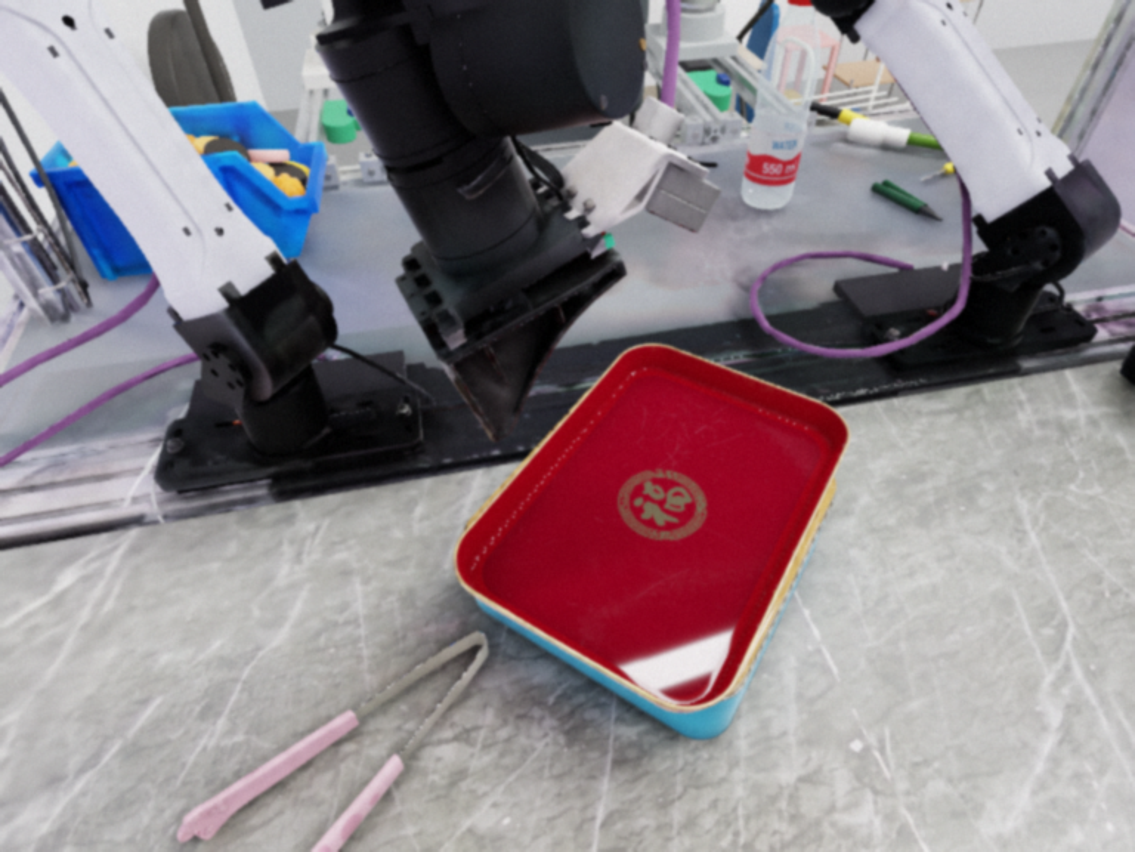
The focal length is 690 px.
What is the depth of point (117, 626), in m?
0.456
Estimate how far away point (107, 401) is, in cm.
60.4
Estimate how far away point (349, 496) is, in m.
0.529
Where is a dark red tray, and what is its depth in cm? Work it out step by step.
Position in the image: (664, 556)
Edge pixels: (535, 451), (786, 577)
Apparent size = √((786 − 535)² + (577 − 451)²) = 281 px
True size ≈ 16.8 cm
Distance = focal length × true size ÷ apparent size = 690 × 16.8 ÷ 281 = 41.3 cm
